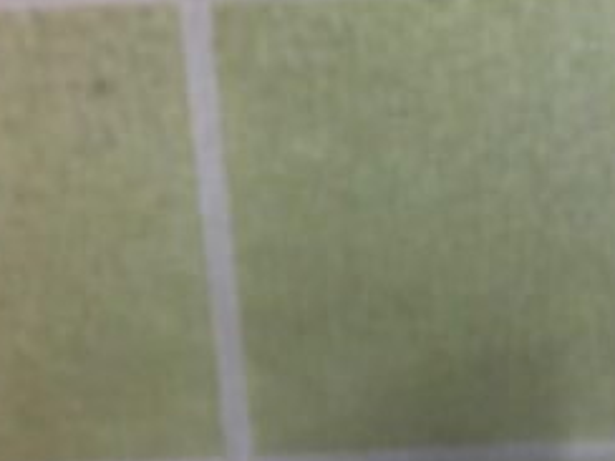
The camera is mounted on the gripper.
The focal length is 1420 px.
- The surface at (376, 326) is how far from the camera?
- Roughly 0.135 m.
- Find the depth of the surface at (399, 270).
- I'd say 0.133 m.
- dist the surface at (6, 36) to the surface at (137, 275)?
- I'd say 0.025 m.
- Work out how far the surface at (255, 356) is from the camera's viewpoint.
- Its depth is about 0.137 m.
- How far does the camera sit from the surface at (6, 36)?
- Estimated at 0.128 m.
